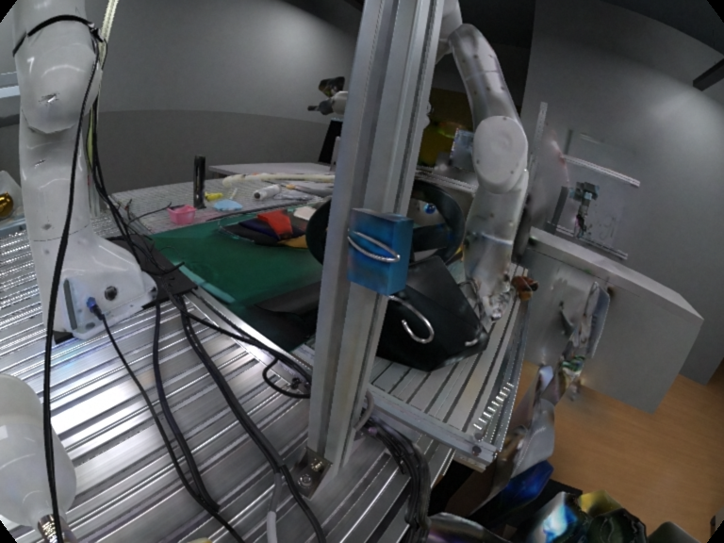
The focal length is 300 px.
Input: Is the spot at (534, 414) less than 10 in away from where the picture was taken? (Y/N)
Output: N.
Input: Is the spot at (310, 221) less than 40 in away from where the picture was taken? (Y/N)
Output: Y.
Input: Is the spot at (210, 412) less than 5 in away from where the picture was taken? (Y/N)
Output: N.
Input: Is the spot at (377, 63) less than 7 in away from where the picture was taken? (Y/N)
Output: Y.
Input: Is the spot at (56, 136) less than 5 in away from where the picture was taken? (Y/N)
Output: N.
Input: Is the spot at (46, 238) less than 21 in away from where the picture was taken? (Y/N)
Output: Y.
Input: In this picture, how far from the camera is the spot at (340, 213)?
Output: 5.7 in.
